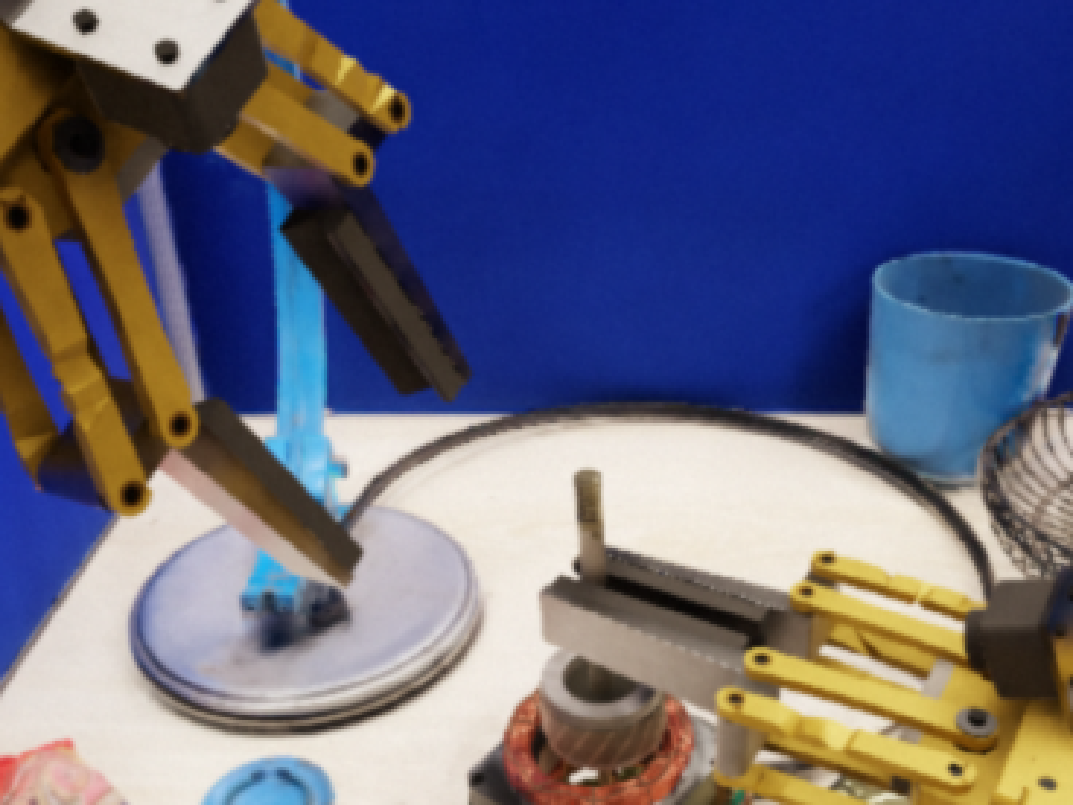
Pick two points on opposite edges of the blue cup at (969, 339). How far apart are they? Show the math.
Physical size ≈ 15.4 cm
Edge pixels: (960, 480), (976, 251)
Size in the image = √((976 - 960)² + (480 - 251)²) = 230 px
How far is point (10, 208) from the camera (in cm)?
20.1
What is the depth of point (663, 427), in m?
0.794
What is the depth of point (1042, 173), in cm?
69.6
